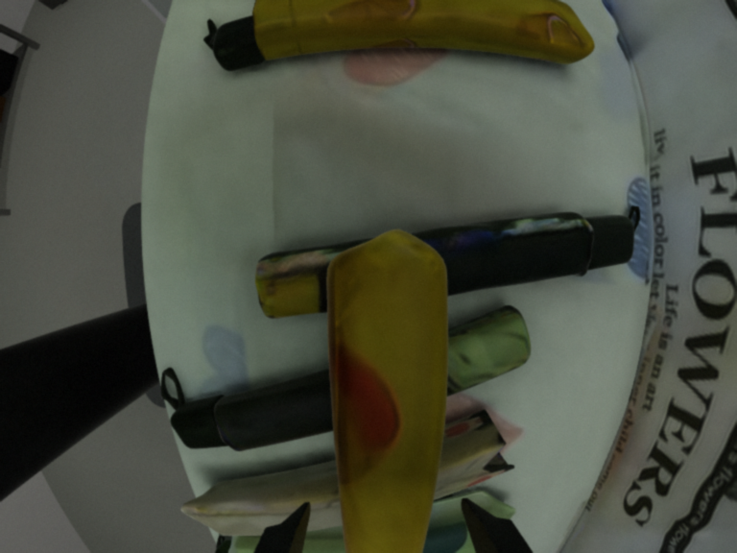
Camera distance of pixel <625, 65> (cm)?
18.6 centimeters
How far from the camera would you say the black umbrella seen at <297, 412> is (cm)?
18.1 centimeters
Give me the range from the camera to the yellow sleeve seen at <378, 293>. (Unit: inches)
4.8 inches
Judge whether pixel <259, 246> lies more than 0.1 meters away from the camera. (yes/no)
Yes
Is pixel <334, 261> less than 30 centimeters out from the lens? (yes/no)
Yes
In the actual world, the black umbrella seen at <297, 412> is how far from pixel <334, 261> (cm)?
10.4 centimeters
